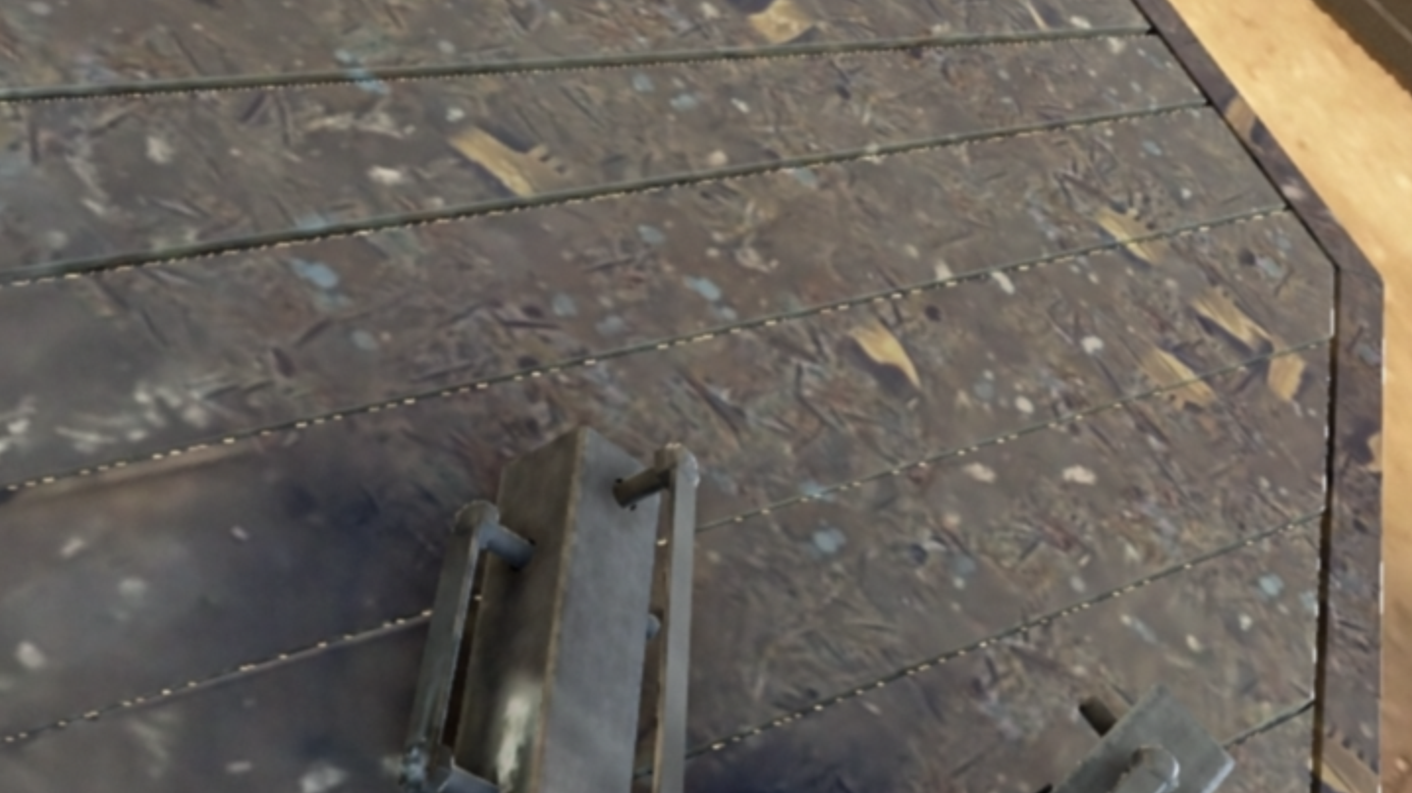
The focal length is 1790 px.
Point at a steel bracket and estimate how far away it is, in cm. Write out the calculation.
Location: (548, 764)
Edges: (416, 689), (686, 702)
Size in the image = √((686 - 416)² + (702 - 689)²) = 270 px
Actual size ≈ 6.7 cm
Depth = focal length · actual size / size in the image = 1790 · 6.7 / 270 = 44.4 cm
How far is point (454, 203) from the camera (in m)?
0.582
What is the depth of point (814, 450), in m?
0.597
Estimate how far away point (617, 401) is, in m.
0.568
